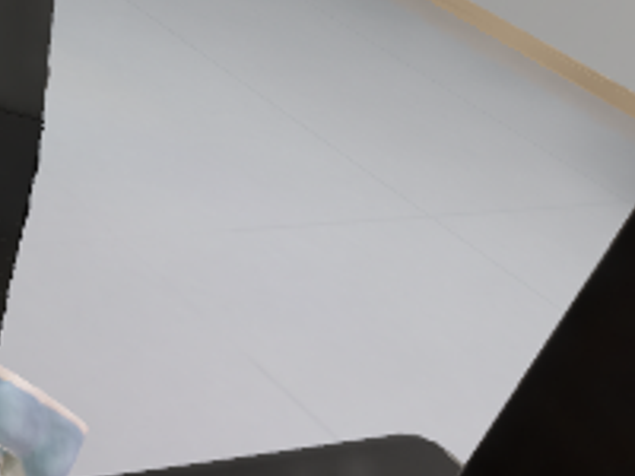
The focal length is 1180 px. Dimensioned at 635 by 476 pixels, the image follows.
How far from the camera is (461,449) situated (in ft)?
5.29

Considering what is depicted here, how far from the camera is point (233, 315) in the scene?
5.475 feet

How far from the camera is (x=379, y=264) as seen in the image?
2048 mm

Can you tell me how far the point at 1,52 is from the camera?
7.36 inches

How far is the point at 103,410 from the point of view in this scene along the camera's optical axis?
1327 mm

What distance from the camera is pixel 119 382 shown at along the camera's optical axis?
1394 millimetres

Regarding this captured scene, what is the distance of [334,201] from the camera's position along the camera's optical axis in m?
2.22

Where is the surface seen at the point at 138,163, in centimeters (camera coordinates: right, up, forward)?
(-30.2, 12.8, 200.5)

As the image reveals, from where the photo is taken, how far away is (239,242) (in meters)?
1.89

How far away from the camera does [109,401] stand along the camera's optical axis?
1.35m

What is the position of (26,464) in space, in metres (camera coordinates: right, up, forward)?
(-0.057, -0.045, 0.226)
